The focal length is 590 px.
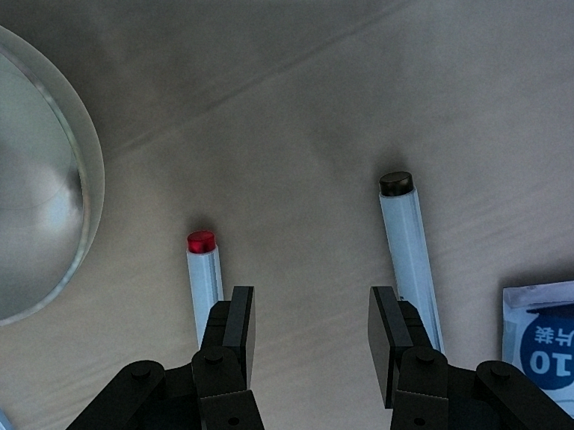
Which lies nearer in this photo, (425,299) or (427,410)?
(427,410)

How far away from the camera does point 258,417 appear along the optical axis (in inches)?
5.11

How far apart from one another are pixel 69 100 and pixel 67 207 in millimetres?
66

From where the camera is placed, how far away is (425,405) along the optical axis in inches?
5.25

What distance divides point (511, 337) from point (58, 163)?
207 millimetres

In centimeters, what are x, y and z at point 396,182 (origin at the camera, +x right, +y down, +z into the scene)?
(4.2, -1.3, 22.9)

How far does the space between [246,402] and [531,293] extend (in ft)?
0.520

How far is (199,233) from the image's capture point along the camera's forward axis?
25.4 cm

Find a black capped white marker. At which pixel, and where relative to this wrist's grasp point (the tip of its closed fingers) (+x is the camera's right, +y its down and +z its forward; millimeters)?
(408, 208), offset (39, -37, 34)

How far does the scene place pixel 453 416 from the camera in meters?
0.154

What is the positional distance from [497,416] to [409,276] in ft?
0.315

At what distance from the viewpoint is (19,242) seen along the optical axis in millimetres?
249

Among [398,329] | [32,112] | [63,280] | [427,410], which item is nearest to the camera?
[427,410]

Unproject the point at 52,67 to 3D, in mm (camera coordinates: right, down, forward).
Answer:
(-78, -49, 197)

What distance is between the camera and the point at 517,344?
25.3 cm

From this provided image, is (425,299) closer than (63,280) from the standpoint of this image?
No

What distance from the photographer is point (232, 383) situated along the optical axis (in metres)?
0.148

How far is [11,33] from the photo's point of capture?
0.191m
